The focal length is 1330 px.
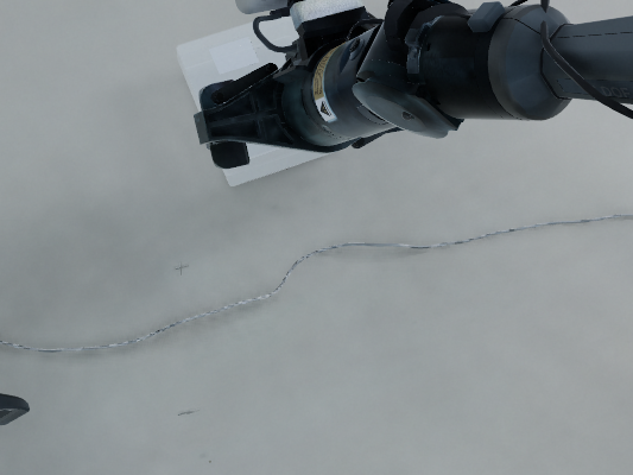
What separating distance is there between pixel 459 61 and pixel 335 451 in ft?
1.047

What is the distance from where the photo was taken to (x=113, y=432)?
34.66 inches

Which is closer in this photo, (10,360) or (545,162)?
(10,360)

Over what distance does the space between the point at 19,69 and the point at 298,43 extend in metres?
0.276

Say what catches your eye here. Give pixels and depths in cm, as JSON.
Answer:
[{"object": "cable", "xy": [51, 350], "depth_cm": 90.0}]

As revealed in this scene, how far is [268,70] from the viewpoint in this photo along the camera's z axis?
0.863m

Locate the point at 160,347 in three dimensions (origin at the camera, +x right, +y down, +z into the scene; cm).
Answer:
(-10.6, 7.5, 90.7)

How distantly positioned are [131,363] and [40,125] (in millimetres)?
202

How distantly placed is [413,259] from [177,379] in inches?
7.28

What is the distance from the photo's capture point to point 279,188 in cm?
96.0

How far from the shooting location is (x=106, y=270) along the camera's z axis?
93.2 centimetres

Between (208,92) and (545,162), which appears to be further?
(545,162)

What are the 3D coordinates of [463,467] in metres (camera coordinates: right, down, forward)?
(0.096, 0.151, 0.871)

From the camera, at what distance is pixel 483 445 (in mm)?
878

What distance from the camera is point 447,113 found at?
69.3cm

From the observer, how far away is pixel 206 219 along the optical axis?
0.949 metres

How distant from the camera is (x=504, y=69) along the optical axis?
0.638 metres

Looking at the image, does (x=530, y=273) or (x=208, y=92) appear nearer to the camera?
(x=208, y=92)
